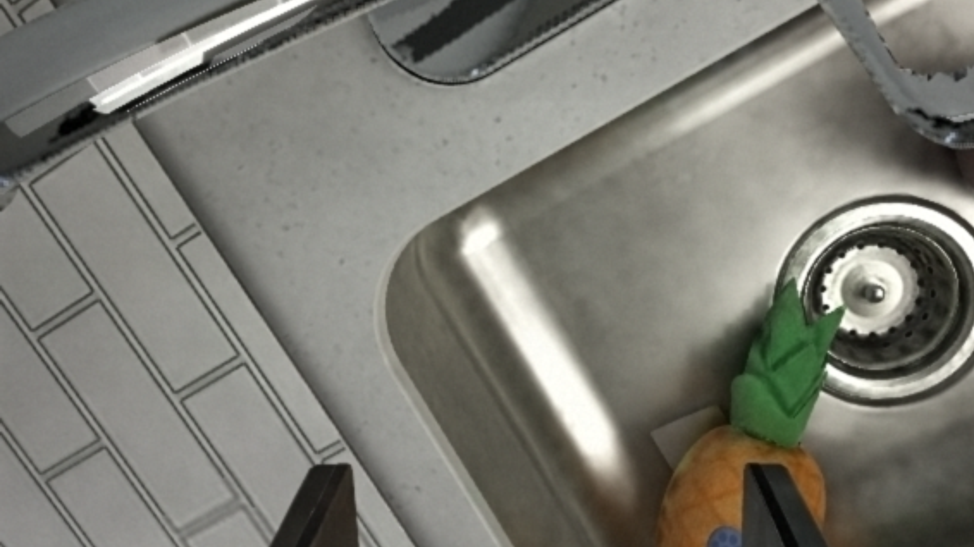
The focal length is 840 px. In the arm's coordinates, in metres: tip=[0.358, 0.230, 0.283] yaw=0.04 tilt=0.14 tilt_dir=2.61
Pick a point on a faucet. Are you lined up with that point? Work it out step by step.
Faucet: pixel (973, 119)
Going straight down, the gripper lands at: (619, 208)
Gap right in the image ~ 0.072 m
Gap up in the image ~ 0.061 m
Image right, in the arm's axes = (cos(yaw), sin(yaw)) = (cos(0.04), sin(0.04)) = (0.999, 0.040)
Image up, in the arm's axes = (-sin(yaw), cos(yaw)) = (-0.040, 0.999)
Move = gap right * image right + gap up * image up = 0.072 * (0.999, 0.040) + 0.061 * (-0.040, 0.999) = (0.069, 0.064) m
Goal = tip + move = (0.358, 0.230) + (0.069, 0.064) = (0.427, 0.294) m
Length of the move = sqrt(0.069**2 + 0.064**2) = 0.094 m
Lined up (within 0.02 m)? 0.094 >= 0.02, so no
